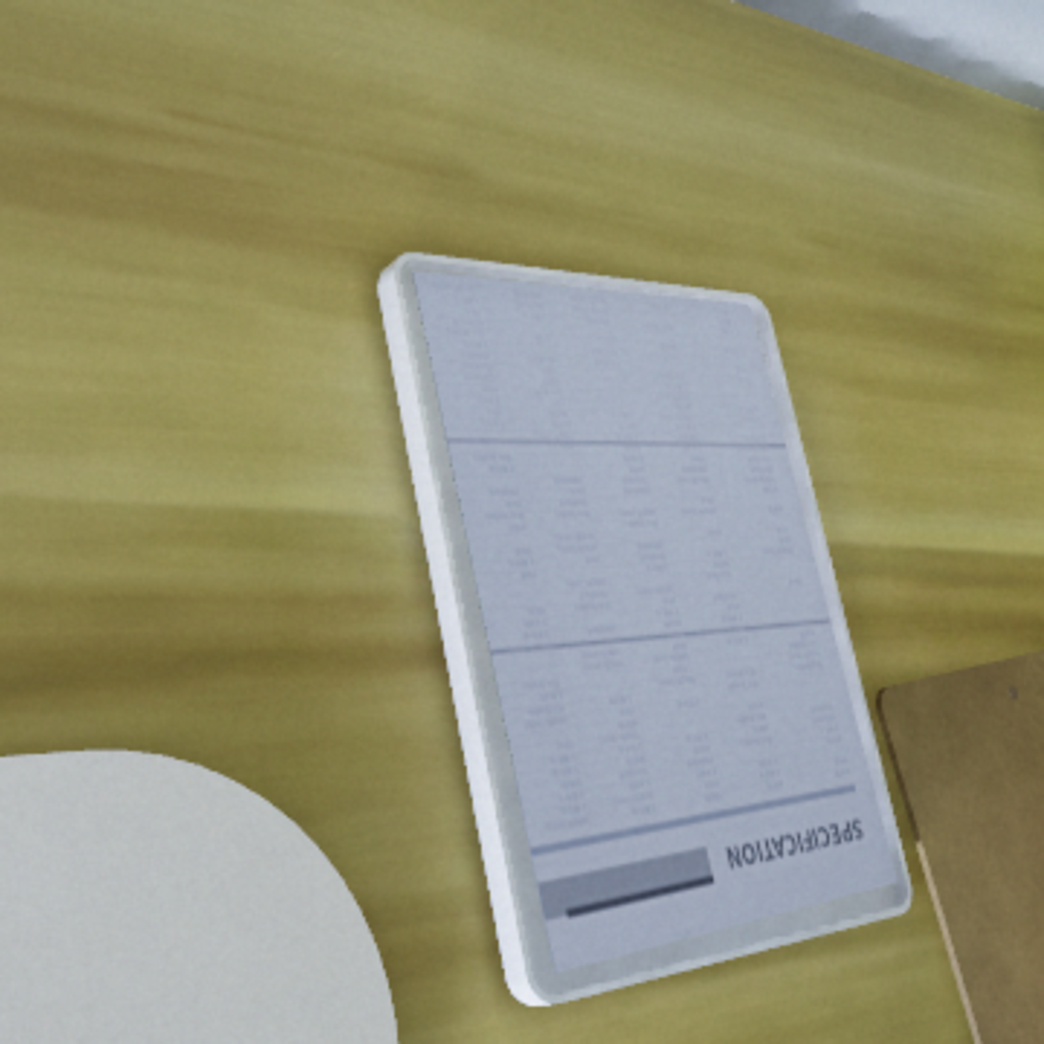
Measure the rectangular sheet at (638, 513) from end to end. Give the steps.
Physical span ~ 20.7 cm
Edge pixels: (592, 290), (726, 927)
Span in the image = sqrt((726 - 592)**2 + (927 - 290)**2) = 651 px
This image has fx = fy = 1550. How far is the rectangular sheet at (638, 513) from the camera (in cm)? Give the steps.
Distance = focal length * physical span / span in the image = 1550 * 20.7 / 651 = 49.3 cm
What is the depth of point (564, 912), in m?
0.43
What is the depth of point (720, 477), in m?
0.52
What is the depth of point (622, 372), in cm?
50.9
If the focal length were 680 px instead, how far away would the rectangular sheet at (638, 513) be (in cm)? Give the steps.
Distance = focal length * physical span / span in the image = 680 * 20.7 / 651 = 21.6 cm
